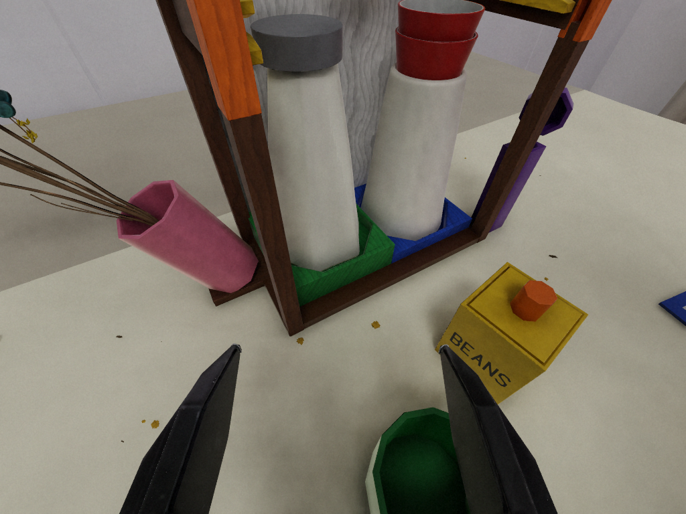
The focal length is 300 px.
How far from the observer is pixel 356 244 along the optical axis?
251 millimetres

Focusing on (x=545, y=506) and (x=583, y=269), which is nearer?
(x=545, y=506)

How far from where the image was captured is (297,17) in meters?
0.17

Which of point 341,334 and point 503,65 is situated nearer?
point 341,334

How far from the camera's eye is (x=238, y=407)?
201 mm

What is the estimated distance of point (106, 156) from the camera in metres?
0.41

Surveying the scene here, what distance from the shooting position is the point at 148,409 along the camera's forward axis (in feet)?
0.66

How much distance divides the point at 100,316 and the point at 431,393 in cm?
26.8

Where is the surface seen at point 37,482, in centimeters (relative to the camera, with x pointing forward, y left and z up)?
(17.4, 17.9, -13.2)

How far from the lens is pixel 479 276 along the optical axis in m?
0.28

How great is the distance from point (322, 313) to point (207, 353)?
0.09 metres

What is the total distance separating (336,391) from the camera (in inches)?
8.20

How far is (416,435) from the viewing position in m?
0.19

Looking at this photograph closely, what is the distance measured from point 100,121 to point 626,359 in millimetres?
713

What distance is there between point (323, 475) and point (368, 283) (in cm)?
13.9

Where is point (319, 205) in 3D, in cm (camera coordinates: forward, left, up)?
(20.7, 1.7, 3.6)

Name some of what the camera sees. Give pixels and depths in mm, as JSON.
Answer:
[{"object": "flower bouquet", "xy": [136, 212], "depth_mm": 197}, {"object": "yellow lid", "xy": [546, 314], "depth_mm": 174}, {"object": "cup", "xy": [440, 57], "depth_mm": 187}]

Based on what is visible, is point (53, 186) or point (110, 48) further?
point (110, 48)
